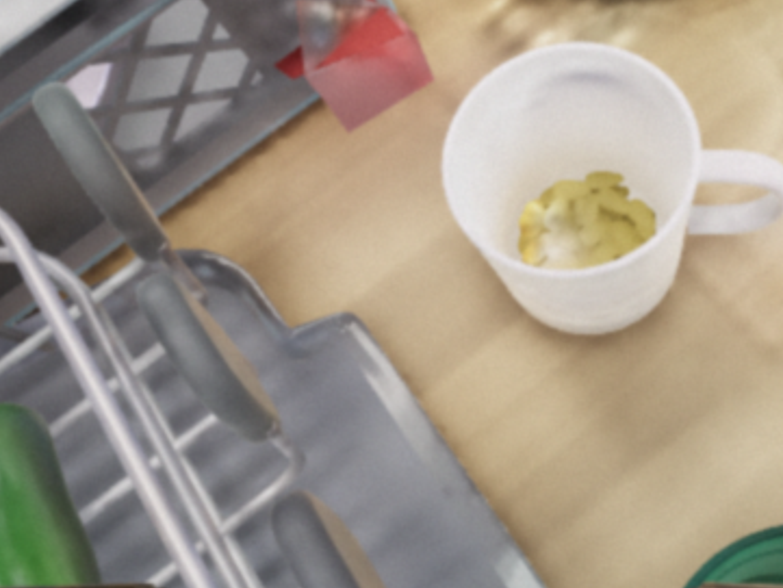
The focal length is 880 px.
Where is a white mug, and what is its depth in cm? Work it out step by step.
Position in the image: (612, 126)
Edge pixels: (520, 54), (676, 272)
Apparent size = sqrt((676 - 520)^2 + (272 - 54)^2) = 268 px
Physical size ≈ 8.4 cm
Depth = focal length * physical size / apparent size = 880 * 8.4 / 268 = 27.6 cm
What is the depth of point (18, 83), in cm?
27.0
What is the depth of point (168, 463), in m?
0.23
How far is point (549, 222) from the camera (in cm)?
31.0
